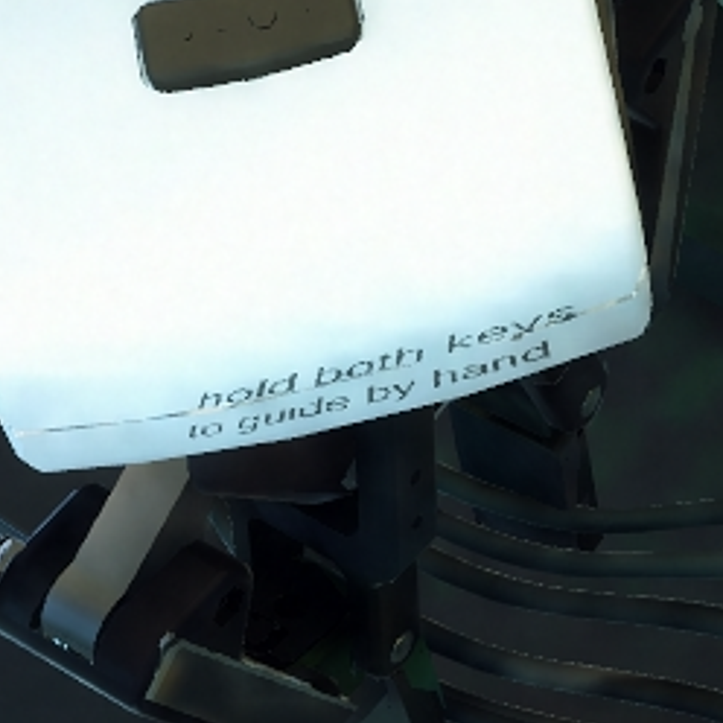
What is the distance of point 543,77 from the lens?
0.275 m

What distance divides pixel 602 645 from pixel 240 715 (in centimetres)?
17.1

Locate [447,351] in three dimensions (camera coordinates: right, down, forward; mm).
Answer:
(8, -1, 275)

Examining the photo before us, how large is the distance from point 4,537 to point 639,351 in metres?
0.244

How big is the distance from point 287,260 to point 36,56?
0.106ft

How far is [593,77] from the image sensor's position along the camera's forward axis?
275 mm

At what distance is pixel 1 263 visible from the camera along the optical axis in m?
0.276

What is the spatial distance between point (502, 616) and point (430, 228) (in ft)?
0.980

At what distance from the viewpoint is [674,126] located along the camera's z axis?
43.4cm

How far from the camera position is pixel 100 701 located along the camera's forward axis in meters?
1.518

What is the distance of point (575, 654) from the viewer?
557 millimetres

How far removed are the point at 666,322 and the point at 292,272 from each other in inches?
13.73

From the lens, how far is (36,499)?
583mm

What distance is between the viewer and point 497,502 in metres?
0.475

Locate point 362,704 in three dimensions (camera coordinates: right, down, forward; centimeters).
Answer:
(0.0, 5.1, 44.4)

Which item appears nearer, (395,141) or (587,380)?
(395,141)

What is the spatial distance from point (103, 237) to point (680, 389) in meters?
0.338

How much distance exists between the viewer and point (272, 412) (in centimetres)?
27.8

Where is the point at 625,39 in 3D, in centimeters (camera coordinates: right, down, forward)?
(3.7, -4.5, 41.8)
